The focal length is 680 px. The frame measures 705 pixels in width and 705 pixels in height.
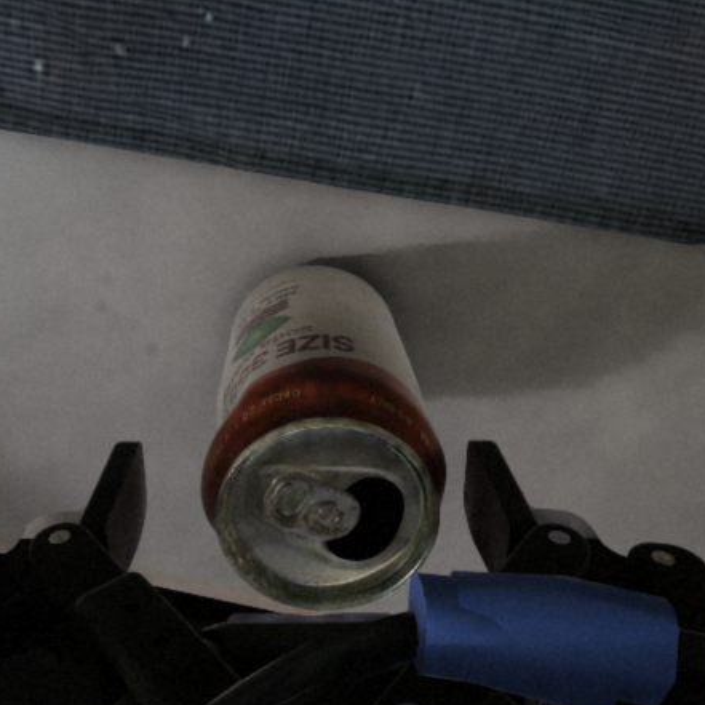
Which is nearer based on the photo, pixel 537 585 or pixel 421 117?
pixel 537 585

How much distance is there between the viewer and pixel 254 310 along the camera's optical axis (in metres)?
0.23

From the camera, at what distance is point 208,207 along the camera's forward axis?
255 millimetres

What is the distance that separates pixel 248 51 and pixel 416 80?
0.06 meters

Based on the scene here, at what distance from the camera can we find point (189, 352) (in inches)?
10.92

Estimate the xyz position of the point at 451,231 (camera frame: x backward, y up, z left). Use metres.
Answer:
(-0.267, 0.048, -0.038)

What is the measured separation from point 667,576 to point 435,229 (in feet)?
0.53

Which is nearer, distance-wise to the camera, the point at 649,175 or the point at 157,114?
the point at 157,114

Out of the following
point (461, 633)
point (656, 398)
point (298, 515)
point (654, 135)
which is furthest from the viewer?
point (656, 398)

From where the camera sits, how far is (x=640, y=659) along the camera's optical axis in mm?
80

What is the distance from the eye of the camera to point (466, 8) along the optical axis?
0.23m

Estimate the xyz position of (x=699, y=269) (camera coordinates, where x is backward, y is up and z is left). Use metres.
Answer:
(-0.282, 0.034, -0.137)

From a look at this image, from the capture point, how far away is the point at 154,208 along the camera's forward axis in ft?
0.83

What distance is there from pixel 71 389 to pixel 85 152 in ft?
0.33

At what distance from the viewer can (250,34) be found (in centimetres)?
23.0

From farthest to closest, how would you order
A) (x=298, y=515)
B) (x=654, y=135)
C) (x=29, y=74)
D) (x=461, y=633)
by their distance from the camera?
(x=654, y=135)
(x=29, y=74)
(x=298, y=515)
(x=461, y=633)

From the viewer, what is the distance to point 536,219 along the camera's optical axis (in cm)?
26.8

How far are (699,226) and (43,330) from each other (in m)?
0.26

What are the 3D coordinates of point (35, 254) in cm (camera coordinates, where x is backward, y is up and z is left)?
(-25.6, 3.8, 12.5)

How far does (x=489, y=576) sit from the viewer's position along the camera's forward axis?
8.8cm

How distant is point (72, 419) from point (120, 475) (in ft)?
0.46

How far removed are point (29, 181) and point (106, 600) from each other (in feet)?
0.61

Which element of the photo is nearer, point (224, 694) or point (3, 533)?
point (224, 694)
